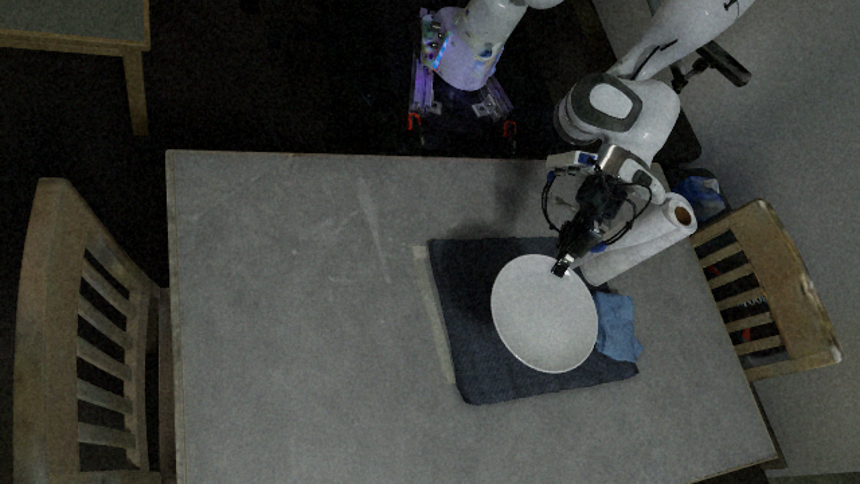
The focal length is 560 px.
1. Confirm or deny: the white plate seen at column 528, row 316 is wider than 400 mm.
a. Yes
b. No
b
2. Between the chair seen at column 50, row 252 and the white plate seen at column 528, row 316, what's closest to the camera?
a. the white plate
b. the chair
b
